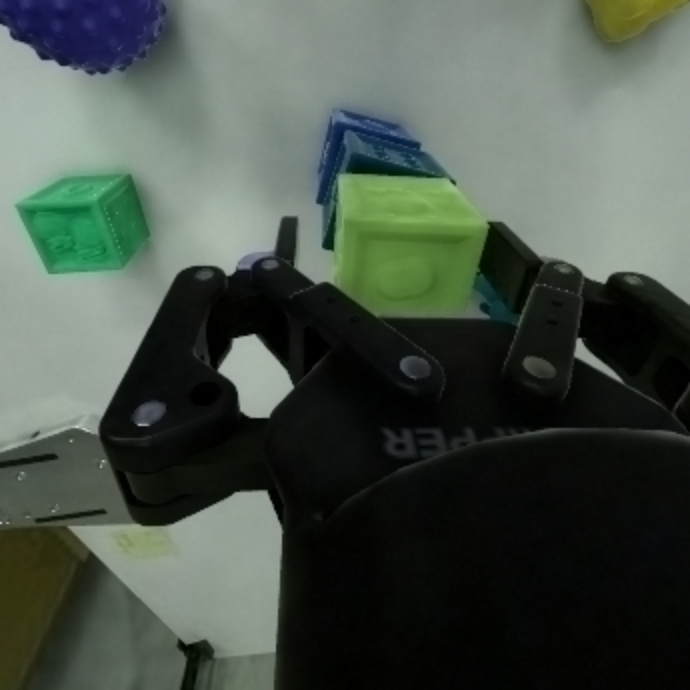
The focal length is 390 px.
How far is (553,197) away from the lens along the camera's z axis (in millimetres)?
293

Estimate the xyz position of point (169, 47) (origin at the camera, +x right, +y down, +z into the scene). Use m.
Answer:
(-0.115, -0.199, 0.204)

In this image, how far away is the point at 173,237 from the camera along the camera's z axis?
11.78 inches

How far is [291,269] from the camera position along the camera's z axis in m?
0.111

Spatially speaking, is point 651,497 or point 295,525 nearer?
point 651,497

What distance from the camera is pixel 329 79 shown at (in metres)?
0.223

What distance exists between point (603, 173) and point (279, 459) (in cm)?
33.5

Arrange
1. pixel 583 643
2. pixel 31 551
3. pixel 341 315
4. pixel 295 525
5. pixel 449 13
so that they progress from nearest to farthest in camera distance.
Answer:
pixel 583 643 < pixel 295 525 < pixel 341 315 < pixel 449 13 < pixel 31 551

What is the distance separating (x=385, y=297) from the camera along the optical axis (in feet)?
0.520

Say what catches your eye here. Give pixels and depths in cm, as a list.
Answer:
- green cube (77, 241): 24.3 cm
- dark blue block (353, 151): 16.6 cm

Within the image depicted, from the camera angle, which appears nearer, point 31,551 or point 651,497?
point 651,497

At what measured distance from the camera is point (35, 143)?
241 millimetres

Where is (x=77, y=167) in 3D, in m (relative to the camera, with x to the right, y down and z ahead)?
(-0.202, -0.141, 0.255)

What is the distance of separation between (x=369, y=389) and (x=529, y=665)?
0.051 meters

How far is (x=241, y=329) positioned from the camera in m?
0.118

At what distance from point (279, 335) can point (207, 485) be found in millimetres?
53

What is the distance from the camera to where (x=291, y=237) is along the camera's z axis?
132 mm

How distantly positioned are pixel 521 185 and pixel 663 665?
31.5 centimetres
